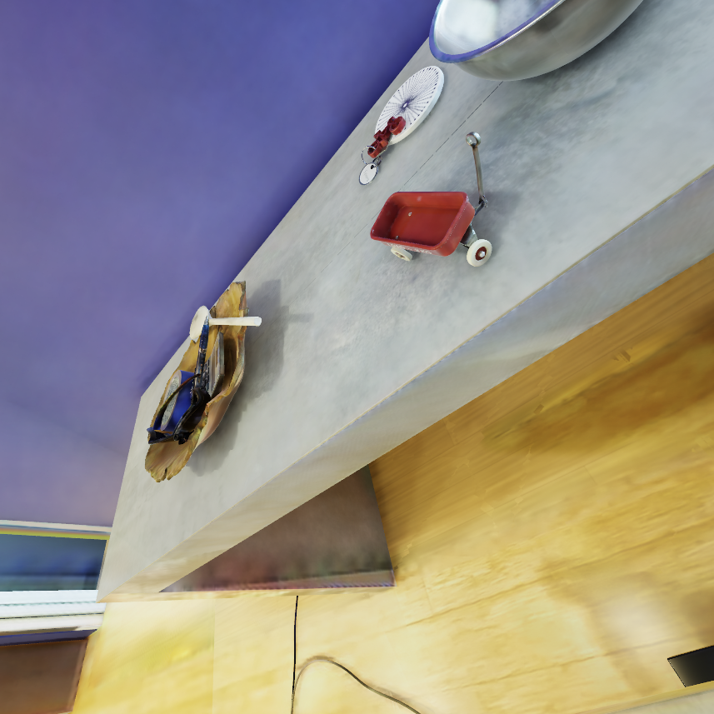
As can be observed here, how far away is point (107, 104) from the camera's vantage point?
0.477 metres

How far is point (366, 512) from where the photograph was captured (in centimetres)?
119.2

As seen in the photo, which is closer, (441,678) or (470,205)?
(470,205)

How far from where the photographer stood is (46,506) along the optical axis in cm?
122.9

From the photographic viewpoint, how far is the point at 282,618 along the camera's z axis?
138.6cm

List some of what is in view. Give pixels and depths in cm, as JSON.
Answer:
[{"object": "red wagon", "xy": [434, 222], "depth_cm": 32.2}, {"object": "long wooden spoon", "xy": [246, 322], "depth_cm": 44.1}, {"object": "black sunglasses", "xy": [178, 435], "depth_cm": 51.3}]

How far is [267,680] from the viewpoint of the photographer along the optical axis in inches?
52.78

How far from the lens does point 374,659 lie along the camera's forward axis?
109.0 cm

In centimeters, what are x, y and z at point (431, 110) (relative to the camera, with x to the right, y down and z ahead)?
(8.6, -28.8, 42.9)

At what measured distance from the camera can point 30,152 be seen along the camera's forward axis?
0.494 m

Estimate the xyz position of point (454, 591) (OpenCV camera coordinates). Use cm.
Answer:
(23.8, 58.3, 99.9)

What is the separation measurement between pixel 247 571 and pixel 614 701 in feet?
2.356

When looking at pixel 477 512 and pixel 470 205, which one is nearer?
pixel 470 205

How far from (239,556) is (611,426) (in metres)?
0.862

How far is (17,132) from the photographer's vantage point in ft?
1.552

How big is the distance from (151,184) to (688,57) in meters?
0.636

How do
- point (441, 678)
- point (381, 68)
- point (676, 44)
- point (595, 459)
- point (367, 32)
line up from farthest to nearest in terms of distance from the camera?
point (441, 678) > point (595, 459) > point (381, 68) > point (367, 32) > point (676, 44)

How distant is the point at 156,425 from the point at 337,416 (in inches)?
13.16
